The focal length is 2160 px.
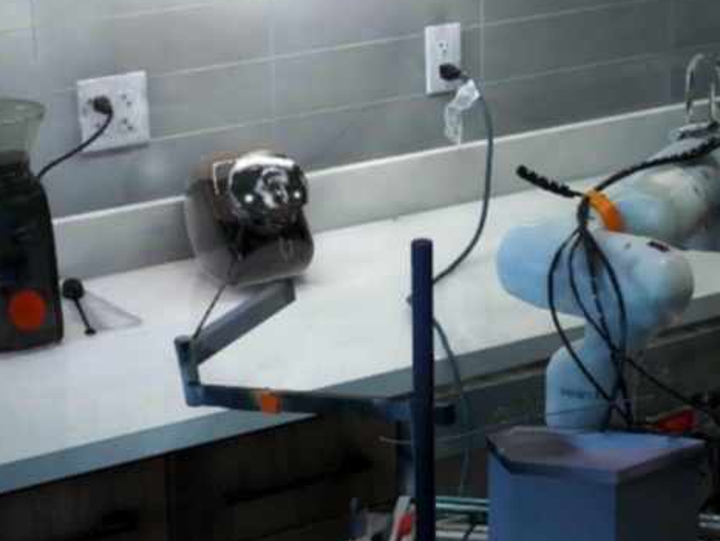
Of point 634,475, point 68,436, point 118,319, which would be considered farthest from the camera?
point 118,319

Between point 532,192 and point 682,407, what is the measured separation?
2.070ft

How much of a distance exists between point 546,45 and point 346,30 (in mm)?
405

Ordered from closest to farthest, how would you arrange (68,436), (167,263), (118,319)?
(68,436), (118,319), (167,263)

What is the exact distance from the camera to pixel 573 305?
2.587m

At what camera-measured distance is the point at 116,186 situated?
341.0cm

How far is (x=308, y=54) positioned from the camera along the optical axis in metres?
3.515

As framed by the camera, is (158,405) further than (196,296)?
No

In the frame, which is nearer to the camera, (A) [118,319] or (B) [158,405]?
(B) [158,405]

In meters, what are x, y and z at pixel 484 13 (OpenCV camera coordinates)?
(0.212, -0.438, 3.664)

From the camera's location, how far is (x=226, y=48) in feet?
11.277

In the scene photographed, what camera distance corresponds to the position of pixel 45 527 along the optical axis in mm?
2833

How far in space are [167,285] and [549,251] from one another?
3.101 feet

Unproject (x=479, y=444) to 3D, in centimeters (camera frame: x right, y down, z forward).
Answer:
(17.3, 25.1, 311.4)

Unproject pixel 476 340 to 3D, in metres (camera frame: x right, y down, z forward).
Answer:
(0.169, 0.102, 3.128)

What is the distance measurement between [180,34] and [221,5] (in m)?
0.084

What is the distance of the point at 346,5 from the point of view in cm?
352.5

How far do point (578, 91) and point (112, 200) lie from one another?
899 millimetres

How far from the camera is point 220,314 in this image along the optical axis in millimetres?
3251

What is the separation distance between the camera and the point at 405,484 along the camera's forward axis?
10.204 feet

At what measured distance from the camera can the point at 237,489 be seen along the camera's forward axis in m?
2.940

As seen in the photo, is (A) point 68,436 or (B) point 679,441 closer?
(B) point 679,441

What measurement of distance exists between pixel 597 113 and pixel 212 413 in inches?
48.31
